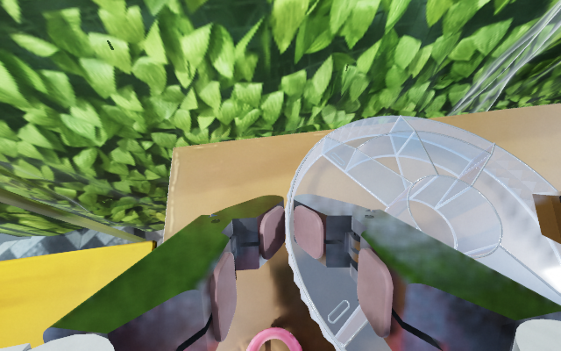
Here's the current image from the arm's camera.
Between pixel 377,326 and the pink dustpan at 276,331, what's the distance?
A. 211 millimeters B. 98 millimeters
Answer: B
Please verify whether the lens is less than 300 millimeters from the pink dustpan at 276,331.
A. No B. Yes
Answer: B
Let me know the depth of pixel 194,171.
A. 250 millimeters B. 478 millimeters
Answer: A
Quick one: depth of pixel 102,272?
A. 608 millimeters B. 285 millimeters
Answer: B
